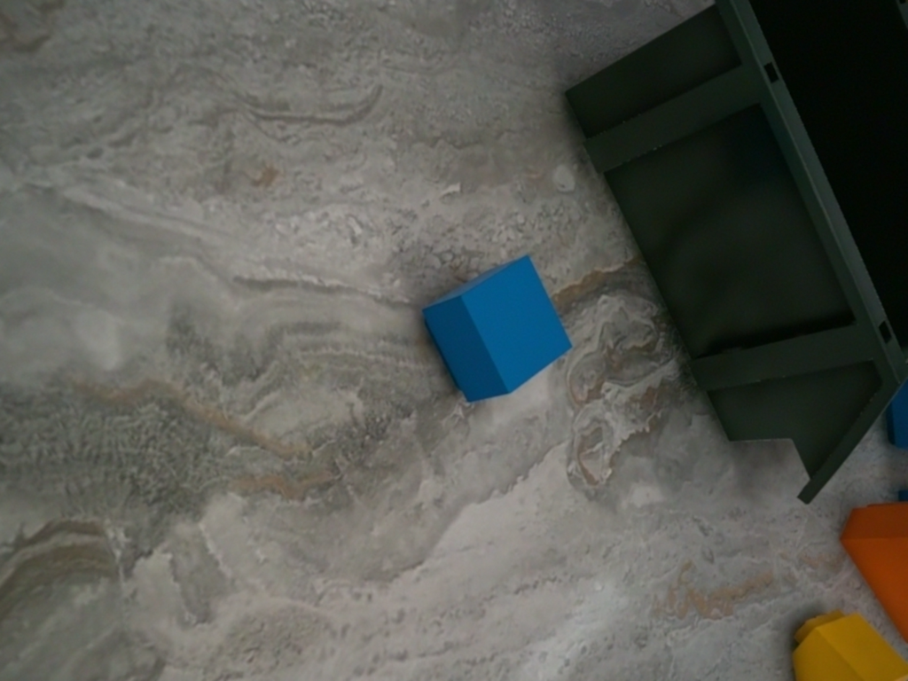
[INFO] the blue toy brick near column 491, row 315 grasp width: 3.7 cm
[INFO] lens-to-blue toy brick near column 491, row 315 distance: 27.7 cm
